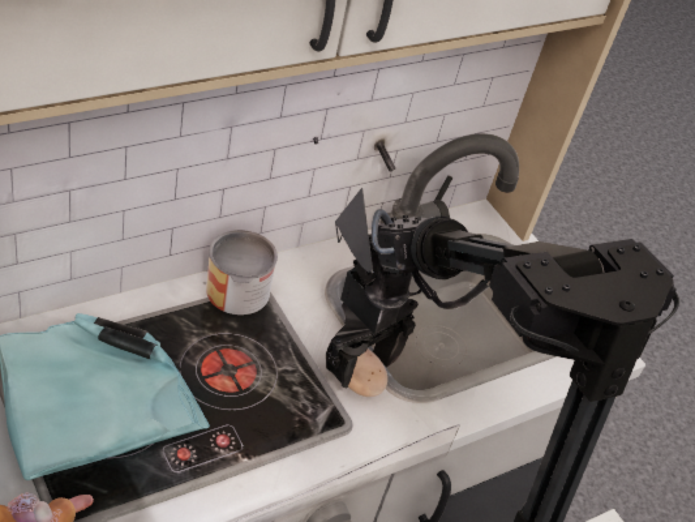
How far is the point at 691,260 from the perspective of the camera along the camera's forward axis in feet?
7.265

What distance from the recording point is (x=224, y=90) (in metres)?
0.890

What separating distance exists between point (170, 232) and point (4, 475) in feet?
0.887

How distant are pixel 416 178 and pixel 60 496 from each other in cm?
46.8

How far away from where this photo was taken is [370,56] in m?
0.858

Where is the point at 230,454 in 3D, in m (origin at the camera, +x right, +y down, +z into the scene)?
(-0.103, 0.169, 0.896)

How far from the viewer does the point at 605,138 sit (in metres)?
2.478

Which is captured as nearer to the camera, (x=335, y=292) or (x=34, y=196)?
(x=34, y=196)

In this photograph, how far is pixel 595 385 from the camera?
596 mm

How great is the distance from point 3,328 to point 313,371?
292mm

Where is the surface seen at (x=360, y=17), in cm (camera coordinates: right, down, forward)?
(1.0, -19.5, 82.1)

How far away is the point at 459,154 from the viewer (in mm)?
1035

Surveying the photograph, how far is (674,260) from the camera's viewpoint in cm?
220.4

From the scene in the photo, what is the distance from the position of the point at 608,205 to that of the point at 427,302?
1.245m

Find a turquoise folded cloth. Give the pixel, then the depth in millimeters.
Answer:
(55,389), 895 millimeters

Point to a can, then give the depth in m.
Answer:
[228,266], 0.989 m

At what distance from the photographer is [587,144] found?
244.8 cm

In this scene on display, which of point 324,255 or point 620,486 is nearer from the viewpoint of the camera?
point 324,255

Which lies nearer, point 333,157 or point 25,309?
point 25,309
